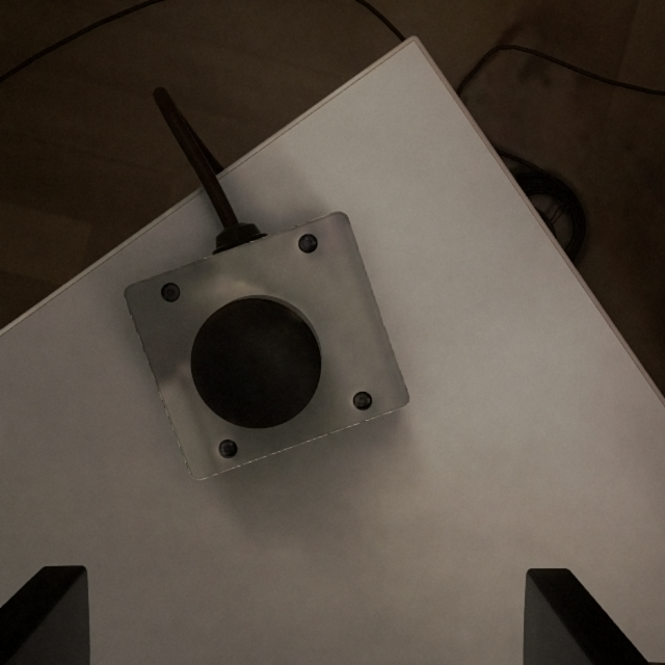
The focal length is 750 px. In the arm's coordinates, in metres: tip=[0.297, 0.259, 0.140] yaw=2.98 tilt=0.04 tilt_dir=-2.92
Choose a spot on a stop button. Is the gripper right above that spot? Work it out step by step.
Stop button: pixel (274, 383)
Spot straight below the gripper: (306, 422)
Error right in the image ≈ -0.010 m
Error up in the image ≈ 0.029 m
Image right, in the arm's axes = (cos(yaw), sin(yaw)) = (cos(2.98), sin(2.98)) = (-0.987, 0.161)
Image up, in the arm's axes = (-sin(yaw), cos(yaw)) = (-0.161, -0.987)
Move = error right * image right + error up * image up = -0.010 * (-0.987, 0.161) + 0.029 * (-0.161, -0.987) = (0.005, -0.030) m
New position = tip + move = (0.297, 0.259) + (0.005, -0.030) = (0.302, 0.229) m
Length of the move = sqrt(0.005^2 + (-0.030)^2) = 0.030 m
Lined up (within 0.02 m)? 0.030 >= 0.02, so no
